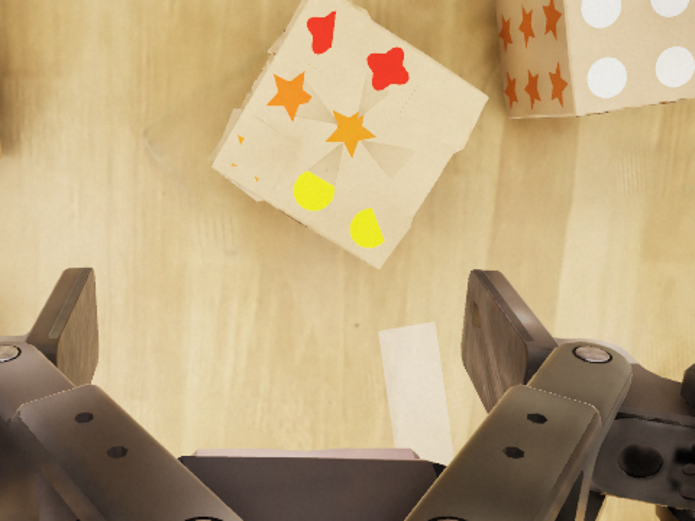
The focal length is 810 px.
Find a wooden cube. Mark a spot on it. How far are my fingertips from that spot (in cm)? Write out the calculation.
Where the fingertips would meet: pixel (280, 296), depth ≈ 18.0 cm
Wooden cube: pixel (364, 180), depth ≈ 22.1 cm
Ahead = object depth − fingertip depth = 22.1 − 18.0 = 4.1 cm
Right of the fingertips ≈ 2.5 cm
Down from the fingertips ≈ -3.0 cm
Distance = √(ahead² + right² + down²) = √(4.1² + 2.5² + (-3.0)²) = 5.7 cm
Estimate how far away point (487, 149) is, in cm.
27.6
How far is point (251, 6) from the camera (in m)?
0.267
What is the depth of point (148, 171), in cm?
27.5
